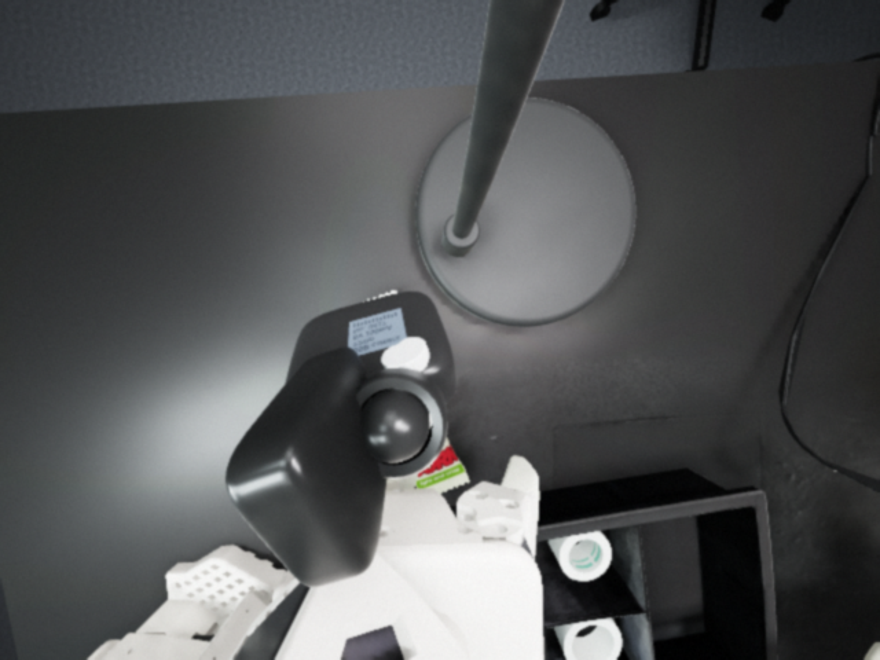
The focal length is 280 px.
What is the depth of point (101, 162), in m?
0.201
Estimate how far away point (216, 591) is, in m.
0.212
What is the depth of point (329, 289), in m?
0.213
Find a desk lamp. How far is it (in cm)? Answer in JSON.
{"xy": [510, 169], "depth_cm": 19.2}
